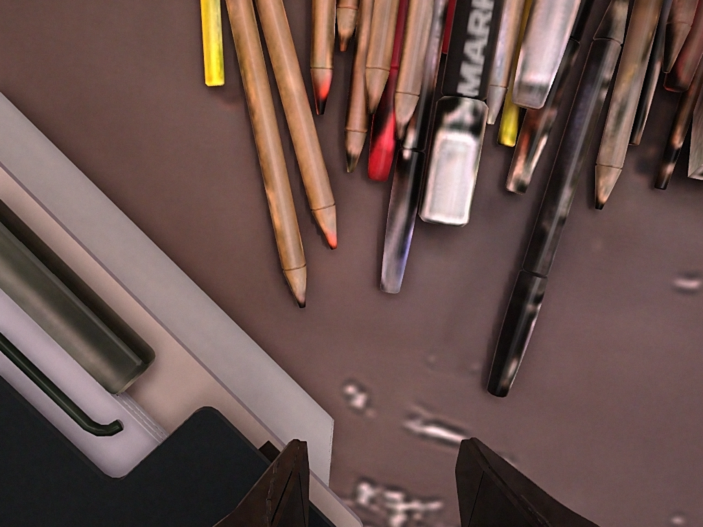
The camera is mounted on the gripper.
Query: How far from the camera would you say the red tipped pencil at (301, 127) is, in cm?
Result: Approximately 21.6 centimeters
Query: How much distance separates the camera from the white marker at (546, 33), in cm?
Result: Approximately 20.1 centimeters
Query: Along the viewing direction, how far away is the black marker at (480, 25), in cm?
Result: Approximately 19.9 centimeters
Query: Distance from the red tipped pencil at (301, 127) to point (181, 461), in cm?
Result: Approximately 11.4 centimeters
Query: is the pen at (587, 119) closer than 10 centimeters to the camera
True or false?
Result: False
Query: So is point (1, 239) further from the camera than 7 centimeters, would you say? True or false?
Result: True
